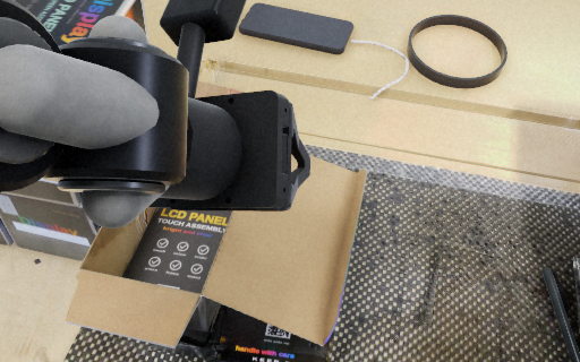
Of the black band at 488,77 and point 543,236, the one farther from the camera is the black band at 488,77.
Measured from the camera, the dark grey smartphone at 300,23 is 82 centimetres away.
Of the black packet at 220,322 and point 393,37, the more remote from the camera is point 393,37.
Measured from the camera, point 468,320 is 52 centimetres away.
